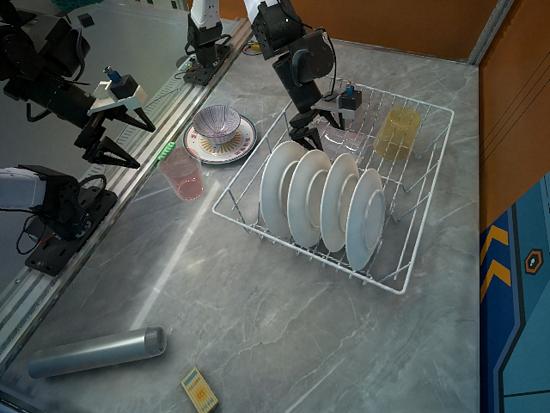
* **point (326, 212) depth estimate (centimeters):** 51.2
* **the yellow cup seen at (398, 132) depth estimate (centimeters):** 65.2
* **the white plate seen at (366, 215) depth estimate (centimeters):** 50.7
